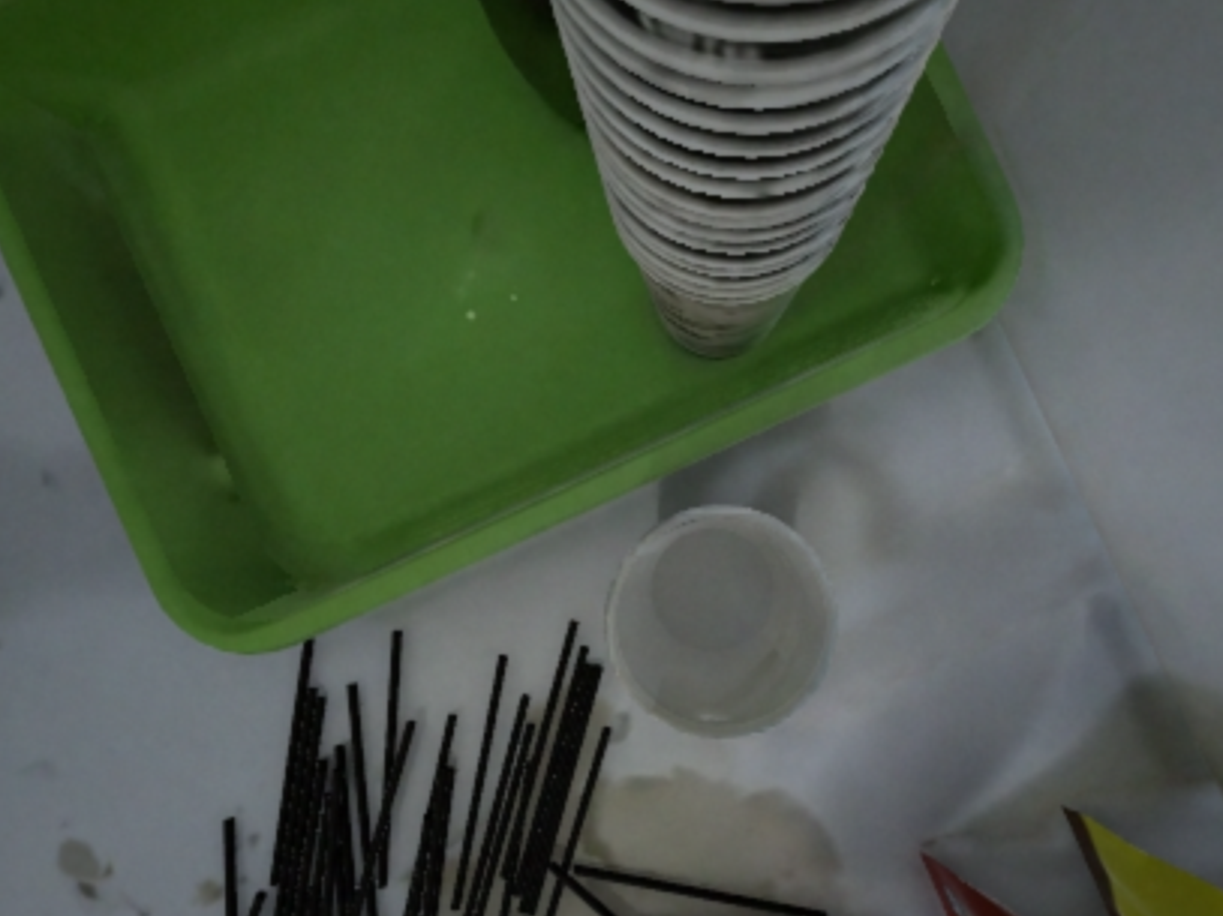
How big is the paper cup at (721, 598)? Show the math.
True size ~ 7.0 cm
Edge pixels: (721, 504), (721, 738)
Size in pixels = 738 - 504 = 234 px
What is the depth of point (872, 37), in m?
0.080
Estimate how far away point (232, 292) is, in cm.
25.4
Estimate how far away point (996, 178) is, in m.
0.212
